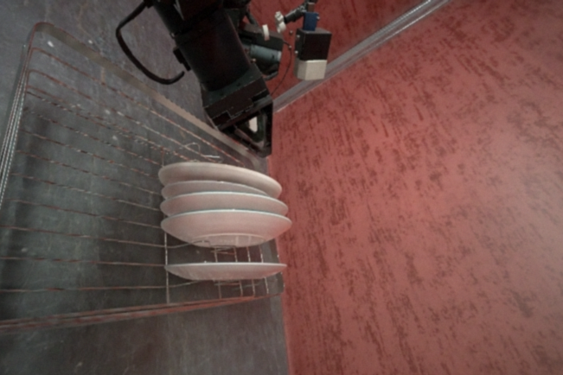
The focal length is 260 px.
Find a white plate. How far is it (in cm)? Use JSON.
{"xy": [256, 180], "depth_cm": 36.5}
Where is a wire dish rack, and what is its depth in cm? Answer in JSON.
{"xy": [8, 141], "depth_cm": 23.6}
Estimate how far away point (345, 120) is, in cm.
81.1
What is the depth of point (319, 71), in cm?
28.2
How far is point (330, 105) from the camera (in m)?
0.879
